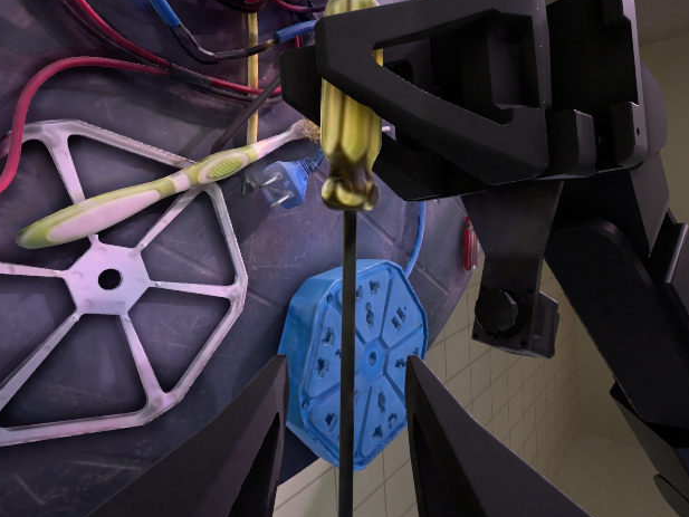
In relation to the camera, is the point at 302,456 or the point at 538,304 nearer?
the point at 538,304

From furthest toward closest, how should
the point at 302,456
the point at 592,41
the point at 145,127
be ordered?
1. the point at 302,456
2. the point at 145,127
3. the point at 592,41

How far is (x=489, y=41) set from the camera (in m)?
0.12

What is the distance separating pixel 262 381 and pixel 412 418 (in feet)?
0.13

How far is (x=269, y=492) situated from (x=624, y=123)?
0.477ft

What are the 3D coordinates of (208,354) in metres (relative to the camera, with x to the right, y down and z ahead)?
(-0.077, 0.053, 0.220)

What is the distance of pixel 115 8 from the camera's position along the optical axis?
7.13 inches

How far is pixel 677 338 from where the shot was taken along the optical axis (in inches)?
8.11

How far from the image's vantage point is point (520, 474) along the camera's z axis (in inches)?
2.36

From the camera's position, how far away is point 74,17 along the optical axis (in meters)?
0.17

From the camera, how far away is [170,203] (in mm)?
206

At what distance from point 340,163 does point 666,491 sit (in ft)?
1.29

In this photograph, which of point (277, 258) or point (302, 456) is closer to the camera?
point (277, 258)

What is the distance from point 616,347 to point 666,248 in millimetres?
65

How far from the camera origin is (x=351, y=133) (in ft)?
0.34

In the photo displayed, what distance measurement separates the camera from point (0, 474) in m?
0.16

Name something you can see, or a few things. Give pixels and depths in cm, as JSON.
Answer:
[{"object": "yellow screwdriver", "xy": [353, 194], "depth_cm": 10.3}]

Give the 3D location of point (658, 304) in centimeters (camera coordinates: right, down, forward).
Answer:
(16.5, 2.4, 20.2)
